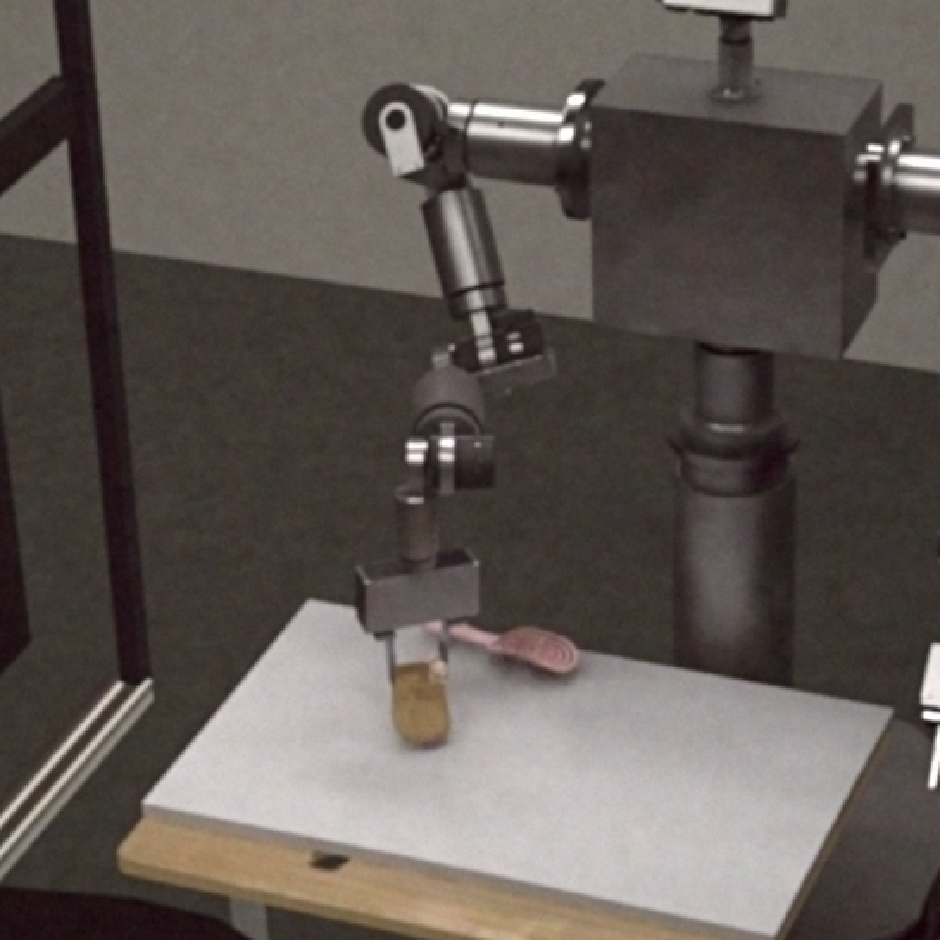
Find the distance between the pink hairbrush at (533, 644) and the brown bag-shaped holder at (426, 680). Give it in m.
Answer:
About 0.18 meters.
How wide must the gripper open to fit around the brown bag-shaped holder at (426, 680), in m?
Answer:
About 0.07 meters.
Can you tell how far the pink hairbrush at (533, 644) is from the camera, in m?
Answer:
About 4.56 meters.
